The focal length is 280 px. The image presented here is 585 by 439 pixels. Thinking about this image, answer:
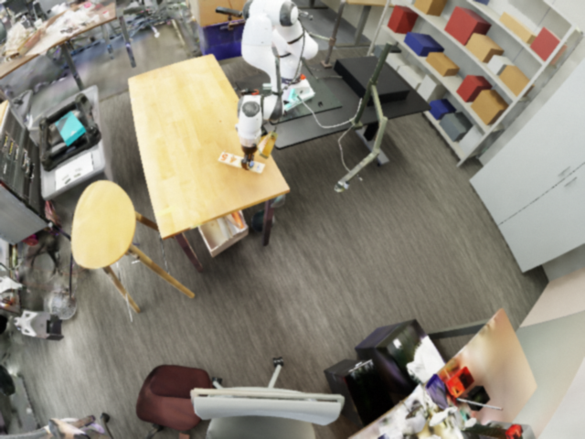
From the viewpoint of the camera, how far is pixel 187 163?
49.38 inches

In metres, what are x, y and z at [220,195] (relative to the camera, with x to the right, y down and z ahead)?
(-0.312, -0.105, 1.206)

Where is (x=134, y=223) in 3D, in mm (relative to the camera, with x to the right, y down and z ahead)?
(-659, 17, 1062)

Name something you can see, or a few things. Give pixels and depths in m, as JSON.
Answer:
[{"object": "stool", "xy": [97, 222], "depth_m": 1.042}]

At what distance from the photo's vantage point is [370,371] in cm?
126.2

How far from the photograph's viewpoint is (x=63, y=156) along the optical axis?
4.829ft

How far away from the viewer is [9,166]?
1158 millimetres

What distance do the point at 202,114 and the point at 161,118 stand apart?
23.1 centimetres

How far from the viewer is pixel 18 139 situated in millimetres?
1300

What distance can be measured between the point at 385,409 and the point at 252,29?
1773 millimetres

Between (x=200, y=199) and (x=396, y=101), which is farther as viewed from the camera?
(x=396, y=101)

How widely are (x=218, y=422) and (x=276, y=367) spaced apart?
62.2cm

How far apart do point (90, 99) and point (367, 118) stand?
6.967 feet

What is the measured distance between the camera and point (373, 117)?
61.33 inches

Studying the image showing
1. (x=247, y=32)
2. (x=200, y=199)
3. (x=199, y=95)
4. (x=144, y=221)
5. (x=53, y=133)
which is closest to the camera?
(x=247, y=32)

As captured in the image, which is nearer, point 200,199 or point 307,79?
point 200,199

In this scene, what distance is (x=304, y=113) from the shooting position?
1.47 m

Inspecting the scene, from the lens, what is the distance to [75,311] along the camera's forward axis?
150.4 cm
